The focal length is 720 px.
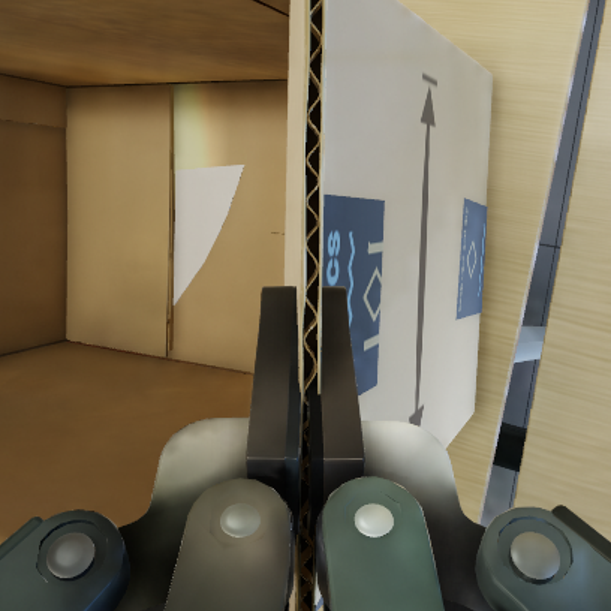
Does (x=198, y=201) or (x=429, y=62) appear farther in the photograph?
(x=198, y=201)

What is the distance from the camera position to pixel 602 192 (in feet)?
1.336

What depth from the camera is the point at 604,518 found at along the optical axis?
0.433 metres

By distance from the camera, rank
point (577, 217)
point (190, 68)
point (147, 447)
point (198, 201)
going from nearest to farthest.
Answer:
point (147, 447) < point (577, 217) < point (190, 68) < point (198, 201)

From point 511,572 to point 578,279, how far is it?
36.7 centimetres

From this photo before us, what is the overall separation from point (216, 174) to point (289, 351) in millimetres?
416

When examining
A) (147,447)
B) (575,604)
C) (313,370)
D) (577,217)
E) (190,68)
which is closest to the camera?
(575,604)

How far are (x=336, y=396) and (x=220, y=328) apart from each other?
1.396ft

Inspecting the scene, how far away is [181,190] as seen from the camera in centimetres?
52.2

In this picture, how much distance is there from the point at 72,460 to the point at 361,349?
0.544 ft

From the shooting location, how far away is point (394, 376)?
293 mm

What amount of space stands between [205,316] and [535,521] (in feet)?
1.481

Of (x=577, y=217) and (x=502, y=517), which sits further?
(x=577, y=217)

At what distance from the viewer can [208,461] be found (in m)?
0.099

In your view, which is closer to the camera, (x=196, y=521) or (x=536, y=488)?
(x=196, y=521)

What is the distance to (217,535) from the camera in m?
0.087

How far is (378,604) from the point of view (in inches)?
3.18

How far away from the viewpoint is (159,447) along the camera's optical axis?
365 millimetres

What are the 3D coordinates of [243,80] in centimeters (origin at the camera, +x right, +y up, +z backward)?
(-4.3, 15.5, -48.4)

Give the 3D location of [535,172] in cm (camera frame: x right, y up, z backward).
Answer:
(13.6, 7.8, -42.1)

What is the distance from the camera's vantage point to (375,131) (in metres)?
0.250

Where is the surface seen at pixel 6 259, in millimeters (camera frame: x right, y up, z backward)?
(-216, 33, -519)

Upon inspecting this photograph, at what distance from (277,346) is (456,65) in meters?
0.274
